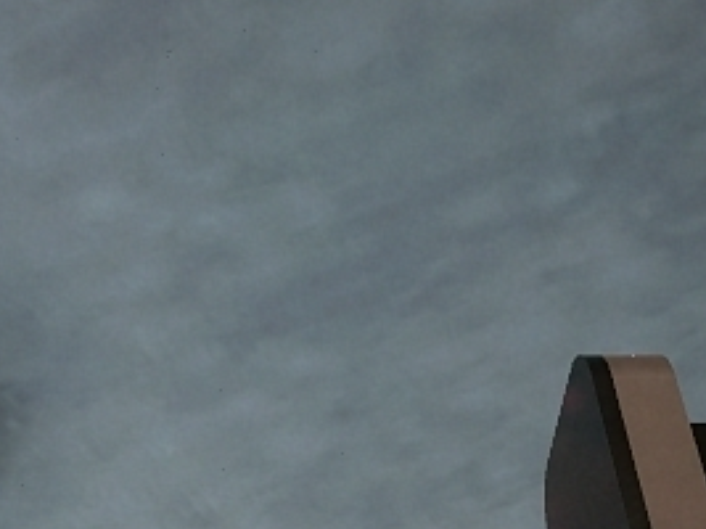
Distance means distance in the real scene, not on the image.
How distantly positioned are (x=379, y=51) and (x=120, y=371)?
0.088 meters

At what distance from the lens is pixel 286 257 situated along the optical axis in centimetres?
29.2

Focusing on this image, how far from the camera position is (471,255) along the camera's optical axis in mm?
296

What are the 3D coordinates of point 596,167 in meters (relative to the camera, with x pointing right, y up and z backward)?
(0.041, 0.016, -0.283)

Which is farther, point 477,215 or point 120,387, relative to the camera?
point 120,387

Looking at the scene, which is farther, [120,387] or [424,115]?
[120,387]

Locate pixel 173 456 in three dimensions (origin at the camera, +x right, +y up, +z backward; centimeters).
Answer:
(-3.6, -3.9, -33.0)

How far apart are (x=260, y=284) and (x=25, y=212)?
0.045 metres

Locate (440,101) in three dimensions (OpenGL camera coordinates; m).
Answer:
(0.014, 0.026, -0.269)

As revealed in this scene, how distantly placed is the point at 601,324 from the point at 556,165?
43 mm

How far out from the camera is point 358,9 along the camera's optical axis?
25.4 centimetres

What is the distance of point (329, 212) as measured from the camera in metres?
0.285

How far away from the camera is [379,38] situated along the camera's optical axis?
259 millimetres

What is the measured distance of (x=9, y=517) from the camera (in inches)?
13.38

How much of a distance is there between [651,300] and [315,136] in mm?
76

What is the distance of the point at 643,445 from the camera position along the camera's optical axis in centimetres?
12.7

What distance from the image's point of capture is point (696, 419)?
1.099ft

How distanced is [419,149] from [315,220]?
0.023 metres

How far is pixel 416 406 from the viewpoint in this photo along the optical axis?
0.325m

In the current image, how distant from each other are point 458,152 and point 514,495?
0.099 meters
